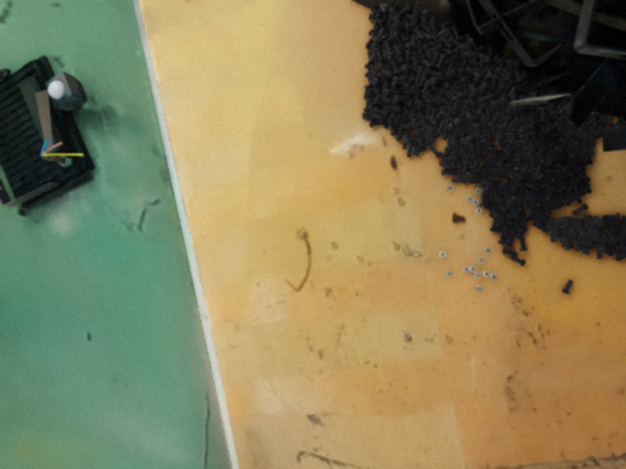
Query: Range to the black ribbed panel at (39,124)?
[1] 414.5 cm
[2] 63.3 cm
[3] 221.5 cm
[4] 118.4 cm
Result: 2
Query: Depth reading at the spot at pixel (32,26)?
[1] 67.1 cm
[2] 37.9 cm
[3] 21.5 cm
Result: 1
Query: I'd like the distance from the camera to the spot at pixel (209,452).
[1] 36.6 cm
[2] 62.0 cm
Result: 2
